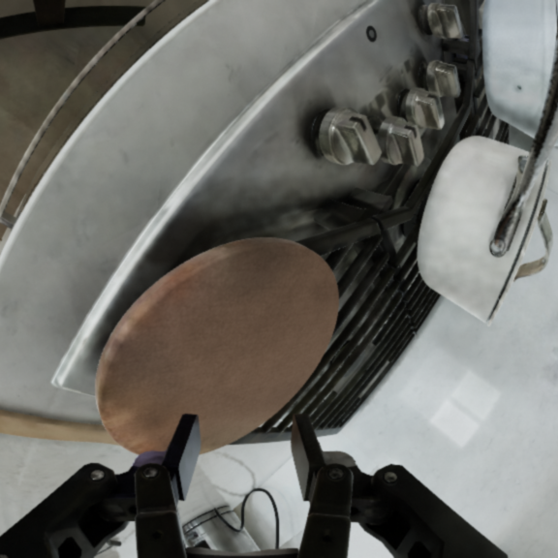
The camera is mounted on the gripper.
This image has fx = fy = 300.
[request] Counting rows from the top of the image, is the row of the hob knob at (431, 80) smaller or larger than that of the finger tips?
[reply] smaller
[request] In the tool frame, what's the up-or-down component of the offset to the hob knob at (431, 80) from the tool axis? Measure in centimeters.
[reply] up 26.1
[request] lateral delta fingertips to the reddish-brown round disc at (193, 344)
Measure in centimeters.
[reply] left 2.8
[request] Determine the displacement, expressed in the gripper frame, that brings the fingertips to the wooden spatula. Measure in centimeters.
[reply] left 15.5, down 5.6, forward 4.4
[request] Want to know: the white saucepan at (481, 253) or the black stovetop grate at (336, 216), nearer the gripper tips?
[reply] black stovetop grate
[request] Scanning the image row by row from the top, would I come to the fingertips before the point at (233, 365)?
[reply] no
